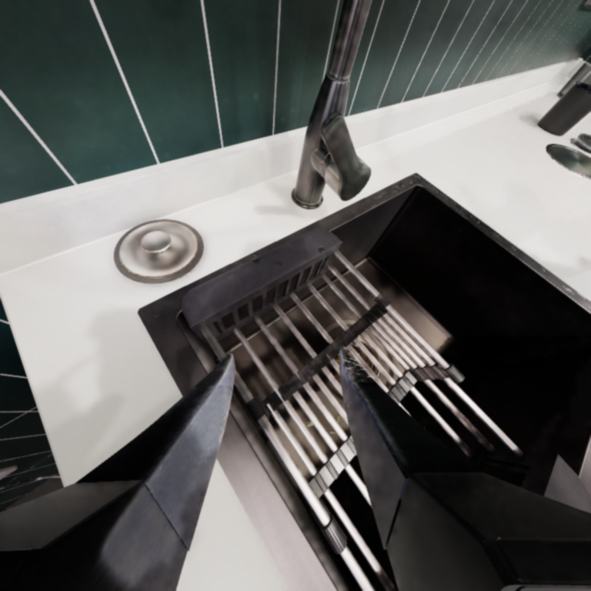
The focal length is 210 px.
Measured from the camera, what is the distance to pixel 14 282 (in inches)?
8.13

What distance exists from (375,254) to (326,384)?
343mm

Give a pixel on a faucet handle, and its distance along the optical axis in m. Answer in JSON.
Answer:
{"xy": [345, 164], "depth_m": 0.203}

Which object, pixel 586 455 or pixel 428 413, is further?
pixel 428 413

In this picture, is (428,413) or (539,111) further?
(539,111)

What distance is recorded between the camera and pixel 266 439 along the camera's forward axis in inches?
13.91

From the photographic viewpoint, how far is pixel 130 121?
19.6 cm

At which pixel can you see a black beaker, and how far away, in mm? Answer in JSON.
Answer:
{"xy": [558, 123], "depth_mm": 608}

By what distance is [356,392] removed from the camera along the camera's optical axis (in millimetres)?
77

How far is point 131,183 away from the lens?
0.723ft

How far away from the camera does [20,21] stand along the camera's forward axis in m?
0.13

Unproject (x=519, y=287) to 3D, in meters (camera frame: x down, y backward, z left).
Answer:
(-0.013, -0.354, -0.369)

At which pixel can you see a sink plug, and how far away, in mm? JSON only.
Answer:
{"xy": [144, 255], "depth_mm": 231}

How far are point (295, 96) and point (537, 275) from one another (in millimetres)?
436

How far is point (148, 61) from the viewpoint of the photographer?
6.91 inches

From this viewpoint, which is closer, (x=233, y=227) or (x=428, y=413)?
(x=233, y=227)

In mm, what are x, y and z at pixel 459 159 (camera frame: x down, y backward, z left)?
(-295, -466, -357)

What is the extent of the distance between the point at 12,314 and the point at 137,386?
0.14m

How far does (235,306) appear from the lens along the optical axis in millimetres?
235

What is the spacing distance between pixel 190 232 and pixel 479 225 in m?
0.45
